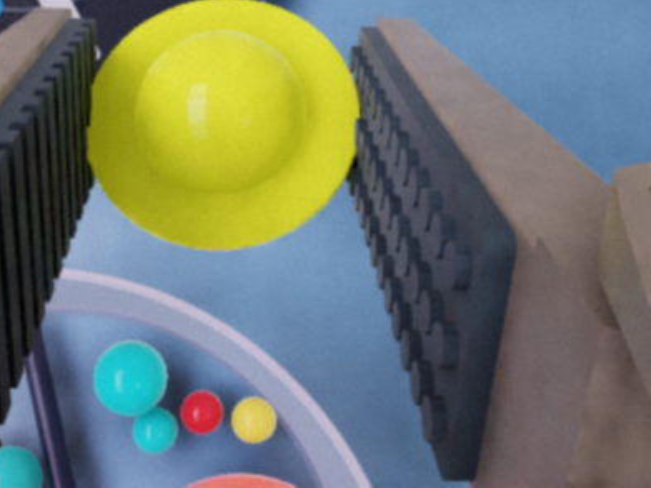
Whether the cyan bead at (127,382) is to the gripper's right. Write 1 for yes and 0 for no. 0
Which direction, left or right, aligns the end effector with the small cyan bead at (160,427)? Left.
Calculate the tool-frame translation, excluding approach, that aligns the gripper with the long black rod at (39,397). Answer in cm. 3.6 cm to the left and 7.4 cm down.
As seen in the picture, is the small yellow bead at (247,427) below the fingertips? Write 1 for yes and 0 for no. 1.
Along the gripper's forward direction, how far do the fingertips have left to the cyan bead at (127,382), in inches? Roughly 1.3 in.
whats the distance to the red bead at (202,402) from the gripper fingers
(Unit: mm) Roughly 82 mm.
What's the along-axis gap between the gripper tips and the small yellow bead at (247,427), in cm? Roughly 3.3 cm.
